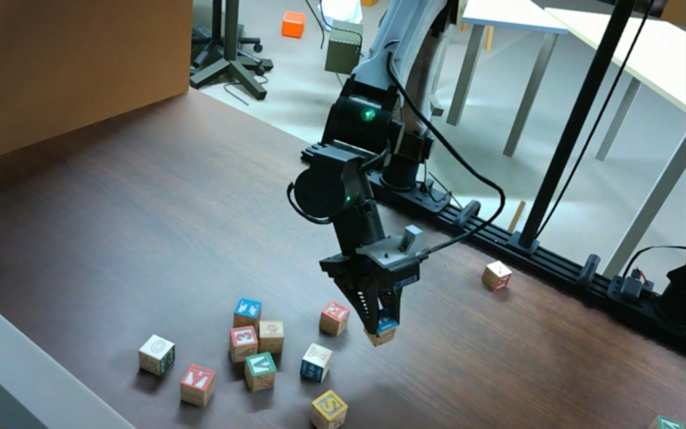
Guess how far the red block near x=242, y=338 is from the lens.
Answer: 28.0 inches
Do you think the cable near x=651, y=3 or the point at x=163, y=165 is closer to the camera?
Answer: the cable near x=651, y=3
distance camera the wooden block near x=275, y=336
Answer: 28.3 inches
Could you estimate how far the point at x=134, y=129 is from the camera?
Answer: 44.8 inches
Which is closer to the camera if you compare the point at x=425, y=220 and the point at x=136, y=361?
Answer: the point at x=136, y=361
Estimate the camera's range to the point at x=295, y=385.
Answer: 27.6 inches
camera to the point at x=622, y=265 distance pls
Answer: 80.9 inches
